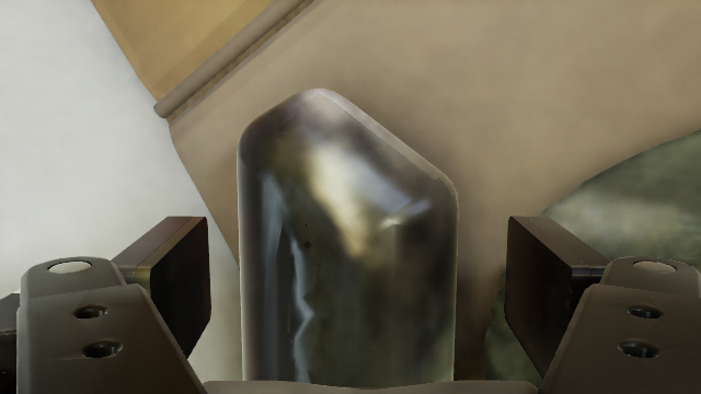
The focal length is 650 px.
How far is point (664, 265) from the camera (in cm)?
8.5
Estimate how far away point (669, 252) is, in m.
0.122
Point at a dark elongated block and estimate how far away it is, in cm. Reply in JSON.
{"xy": [359, 218], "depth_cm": 13.5}
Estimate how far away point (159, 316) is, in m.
0.058
